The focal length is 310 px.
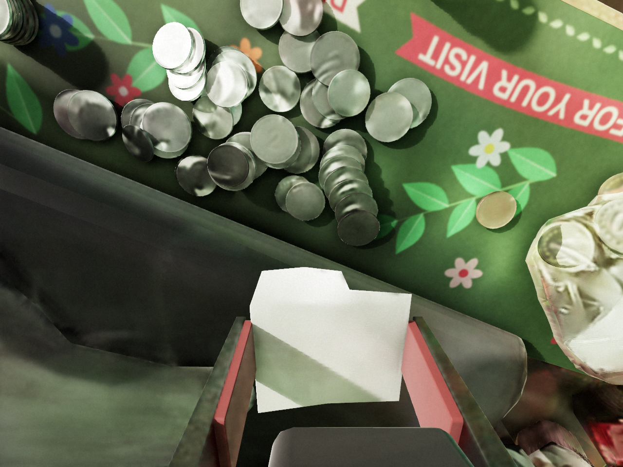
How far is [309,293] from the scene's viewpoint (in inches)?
4.35

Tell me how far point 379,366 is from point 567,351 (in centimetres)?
13.4

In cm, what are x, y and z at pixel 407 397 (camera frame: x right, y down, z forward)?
(6.2, 10.6, 20.1)

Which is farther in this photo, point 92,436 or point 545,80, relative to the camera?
point 92,436

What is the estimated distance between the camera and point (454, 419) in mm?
79

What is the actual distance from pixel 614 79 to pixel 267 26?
180mm

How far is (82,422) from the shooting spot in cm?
17.6

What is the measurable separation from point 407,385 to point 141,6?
206 millimetres

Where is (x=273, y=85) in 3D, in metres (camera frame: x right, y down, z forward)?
(-0.020, -0.076, 0.159)

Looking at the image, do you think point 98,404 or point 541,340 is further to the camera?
point 541,340

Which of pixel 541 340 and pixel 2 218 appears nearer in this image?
pixel 2 218

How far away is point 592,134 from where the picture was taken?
0.171 m

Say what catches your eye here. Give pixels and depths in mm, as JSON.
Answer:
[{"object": "white paper scrap", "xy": [302, 354], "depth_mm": 121}, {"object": "coin", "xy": [357, 228], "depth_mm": 184}]

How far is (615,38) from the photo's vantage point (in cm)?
15.5

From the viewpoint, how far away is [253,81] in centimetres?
15.7

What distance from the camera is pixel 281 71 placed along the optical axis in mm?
157

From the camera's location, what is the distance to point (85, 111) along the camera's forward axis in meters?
0.161
